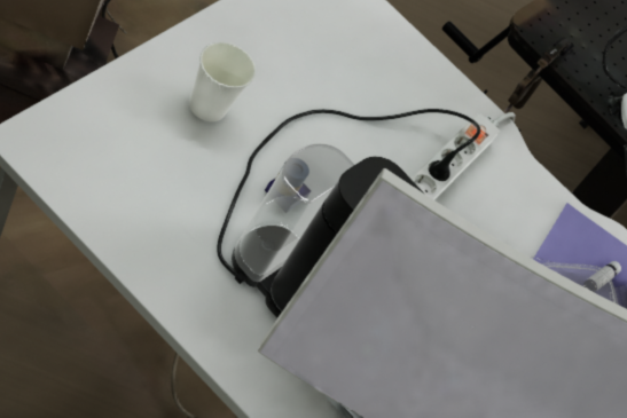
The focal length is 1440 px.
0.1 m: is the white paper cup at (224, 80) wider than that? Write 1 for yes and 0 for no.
0
